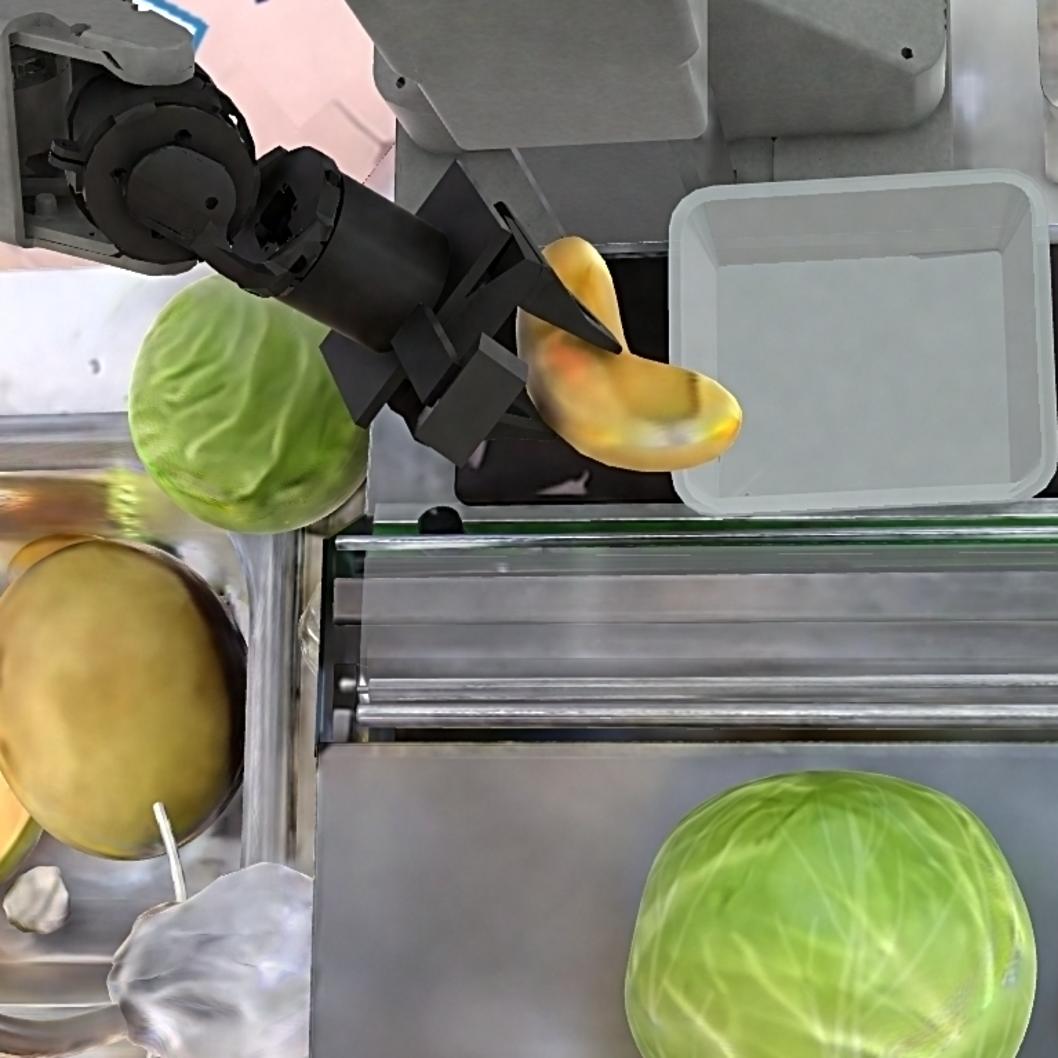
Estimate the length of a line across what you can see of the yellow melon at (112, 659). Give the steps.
Real span ≈ 19.9 cm
Edges: (106, 859), (117, 539)
Apparent span = √((117 − 106)² + (859 − 539)²) = 320 px
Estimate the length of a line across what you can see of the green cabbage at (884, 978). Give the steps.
Real span ≈ 15.7 cm
Edges: (634, 929), (1031, 1008)
Apparent span = √((1031 − 634)² + (1008 − 929)²) = 405 px
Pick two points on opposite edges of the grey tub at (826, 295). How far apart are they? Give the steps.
Real span ≈ 17.5 cm
Edges: (669, 351), (1052, 332)
Apparent span = √((1052 − 669)² + (351 − 332)²) = 383 px
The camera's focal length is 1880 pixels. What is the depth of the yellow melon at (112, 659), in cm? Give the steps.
Distance = focal length × real span ÷ apparent span = 1880 × 19.9 ÷ 320 = 116.9 cm
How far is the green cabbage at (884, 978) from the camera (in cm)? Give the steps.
Distance = focal length × real span ÷ apparent span = 1880 × 15.7 ÷ 405 = 72.9 cm
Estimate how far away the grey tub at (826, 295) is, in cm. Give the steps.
Distance = focal length × real span ÷ apparent span = 1880 × 17.5 ÷ 383 = 85.9 cm
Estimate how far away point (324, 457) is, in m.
0.97
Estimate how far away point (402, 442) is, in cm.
96.0
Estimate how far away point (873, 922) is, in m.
0.71
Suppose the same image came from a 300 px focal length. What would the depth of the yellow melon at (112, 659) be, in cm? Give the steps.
Distance = focal length × real span ÷ apparent span = 300 × 19.9 ÷ 320 = 18.7 cm
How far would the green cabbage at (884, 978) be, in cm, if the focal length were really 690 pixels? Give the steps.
Distance = focal length × real span ÷ apparent span = 690 × 15.7 ÷ 405 = 26.7 cm
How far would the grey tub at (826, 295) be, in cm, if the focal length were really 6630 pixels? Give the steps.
Distance = focal length × real span ÷ apparent span = 6630 × 17.5 ÷ 383 = 302.9 cm
